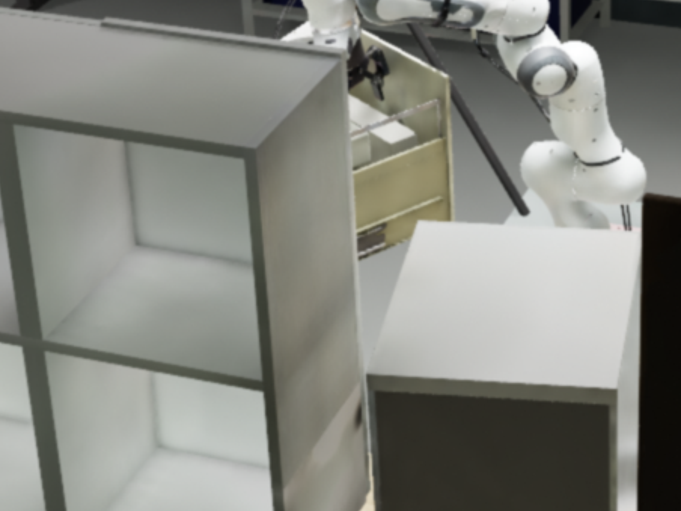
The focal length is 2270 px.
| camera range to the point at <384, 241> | 4.19 m |
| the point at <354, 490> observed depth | 3.45 m |
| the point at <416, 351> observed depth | 3.45 m |
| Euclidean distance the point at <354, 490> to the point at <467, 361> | 0.26 m |
